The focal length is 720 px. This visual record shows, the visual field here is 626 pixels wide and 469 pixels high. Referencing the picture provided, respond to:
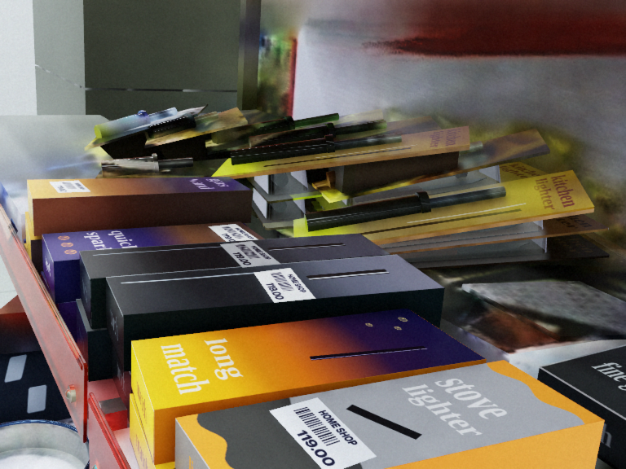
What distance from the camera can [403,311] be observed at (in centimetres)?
43.6

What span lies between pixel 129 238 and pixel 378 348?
0.226 meters

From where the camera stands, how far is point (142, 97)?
157.5 cm

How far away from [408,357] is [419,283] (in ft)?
0.280

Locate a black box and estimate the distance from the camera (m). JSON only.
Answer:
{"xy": [275, 251], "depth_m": 0.495}

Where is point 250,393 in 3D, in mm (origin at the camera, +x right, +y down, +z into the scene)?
(-28, 72, 327)

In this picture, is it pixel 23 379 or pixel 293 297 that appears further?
pixel 23 379

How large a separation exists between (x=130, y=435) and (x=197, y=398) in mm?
82

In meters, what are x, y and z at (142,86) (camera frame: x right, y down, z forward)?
(-0.372, -0.322, 1.569)

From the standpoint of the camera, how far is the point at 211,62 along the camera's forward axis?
163.1cm

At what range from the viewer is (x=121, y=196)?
1.765ft

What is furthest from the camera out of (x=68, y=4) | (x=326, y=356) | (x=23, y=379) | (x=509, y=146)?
(x=68, y=4)

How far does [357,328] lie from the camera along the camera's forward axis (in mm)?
406

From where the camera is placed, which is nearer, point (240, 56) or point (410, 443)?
point (410, 443)

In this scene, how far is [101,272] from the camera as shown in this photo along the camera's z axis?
1.419 feet

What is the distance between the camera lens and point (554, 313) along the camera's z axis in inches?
20.15

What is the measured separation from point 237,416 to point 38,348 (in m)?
0.679

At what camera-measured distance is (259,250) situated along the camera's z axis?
0.493 metres
